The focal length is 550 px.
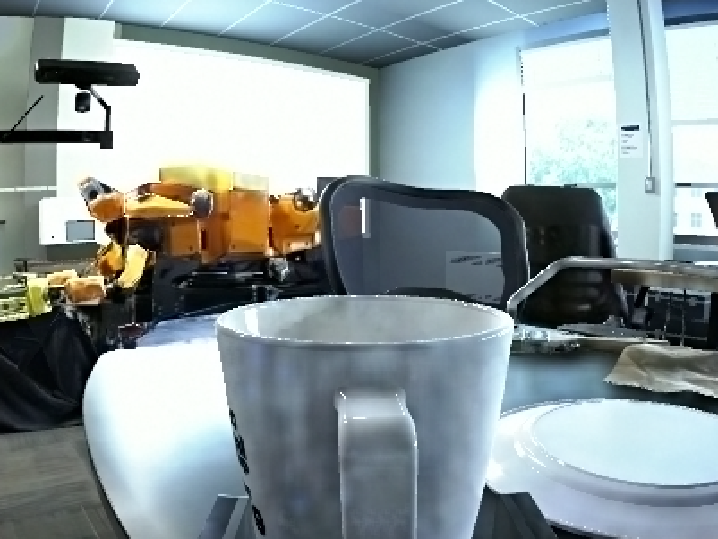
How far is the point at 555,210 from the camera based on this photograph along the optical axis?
1.937 meters

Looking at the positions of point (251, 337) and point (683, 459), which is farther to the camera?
point (683, 459)

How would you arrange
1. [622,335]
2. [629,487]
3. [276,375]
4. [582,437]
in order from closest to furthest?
[276,375], [629,487], [582,437], [622,335]

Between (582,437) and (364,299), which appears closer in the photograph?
(364,299)

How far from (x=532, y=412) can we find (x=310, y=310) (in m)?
0.179

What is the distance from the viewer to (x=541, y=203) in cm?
194.4

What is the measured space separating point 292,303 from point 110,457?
0.147 m

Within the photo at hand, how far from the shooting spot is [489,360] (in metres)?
0.144

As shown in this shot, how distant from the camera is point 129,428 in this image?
306 mm

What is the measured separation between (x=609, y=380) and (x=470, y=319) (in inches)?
10.20

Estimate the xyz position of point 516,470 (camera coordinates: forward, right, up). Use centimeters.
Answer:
(23.9, 7.4, -9.3)

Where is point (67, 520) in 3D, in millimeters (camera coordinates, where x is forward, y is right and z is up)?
(1355, -868, -725)

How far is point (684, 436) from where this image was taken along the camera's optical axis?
0.248 m

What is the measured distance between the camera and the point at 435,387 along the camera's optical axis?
0.441 feet

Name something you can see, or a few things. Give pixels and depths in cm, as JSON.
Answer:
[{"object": "white plate", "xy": [643, 496], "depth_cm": 19.3}, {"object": "white mug", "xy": [373, 398], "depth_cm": 12.1}, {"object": "beige napkin", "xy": [658, 359], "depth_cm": 41.4}]

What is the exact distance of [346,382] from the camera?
0.429ft

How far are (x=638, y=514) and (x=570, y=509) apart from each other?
29 mm

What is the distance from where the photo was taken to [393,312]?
218 millimetres
